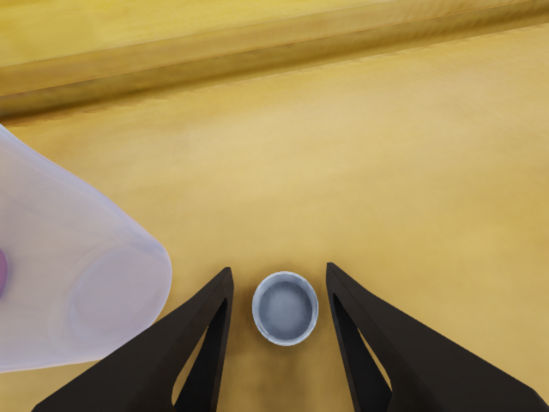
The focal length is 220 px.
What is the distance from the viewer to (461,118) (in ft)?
0.64

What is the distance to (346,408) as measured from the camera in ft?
0.32

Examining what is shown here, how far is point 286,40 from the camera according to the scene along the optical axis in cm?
21.6

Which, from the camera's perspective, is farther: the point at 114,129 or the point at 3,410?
the point at 114,129

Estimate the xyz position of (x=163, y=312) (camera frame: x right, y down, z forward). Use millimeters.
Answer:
(-63, 61, 123)

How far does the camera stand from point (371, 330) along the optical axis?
6.2 cm

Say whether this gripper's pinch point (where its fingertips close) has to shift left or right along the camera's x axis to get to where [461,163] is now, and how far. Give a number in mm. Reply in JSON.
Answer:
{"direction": "right", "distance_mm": 142}

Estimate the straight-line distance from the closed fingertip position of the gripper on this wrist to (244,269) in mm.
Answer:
28

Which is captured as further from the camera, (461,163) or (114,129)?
(114,129)

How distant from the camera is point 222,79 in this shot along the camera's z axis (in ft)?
0.80

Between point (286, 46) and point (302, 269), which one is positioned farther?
point (286, 46)

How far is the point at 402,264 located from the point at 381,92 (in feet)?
0.59

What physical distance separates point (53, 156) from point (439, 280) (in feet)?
1.05

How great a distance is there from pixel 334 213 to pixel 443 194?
7.9 centimetres

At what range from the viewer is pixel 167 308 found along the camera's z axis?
0.407 ft

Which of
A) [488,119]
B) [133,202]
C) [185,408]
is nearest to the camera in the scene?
[185,408]

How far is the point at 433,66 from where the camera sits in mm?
243

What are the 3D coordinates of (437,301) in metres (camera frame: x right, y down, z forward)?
(0.088, 0.052, 0.118)

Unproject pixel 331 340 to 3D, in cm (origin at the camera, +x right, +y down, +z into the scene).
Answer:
(2.9, 6.9, 11.1)

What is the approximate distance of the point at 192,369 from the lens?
85 millimetres

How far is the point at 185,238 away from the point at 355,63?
0.884 feet

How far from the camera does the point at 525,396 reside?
38mm

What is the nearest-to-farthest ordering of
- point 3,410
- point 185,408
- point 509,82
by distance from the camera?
point 185,408 < point 3,410 < point 509,82

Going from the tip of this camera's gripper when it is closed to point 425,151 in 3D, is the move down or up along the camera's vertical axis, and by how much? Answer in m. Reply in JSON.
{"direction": "up", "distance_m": 0.080}

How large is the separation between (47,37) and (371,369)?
1.227 ft

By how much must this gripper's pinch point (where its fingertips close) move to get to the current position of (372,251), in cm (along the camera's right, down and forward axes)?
(5.9, -0.7, 2.0)
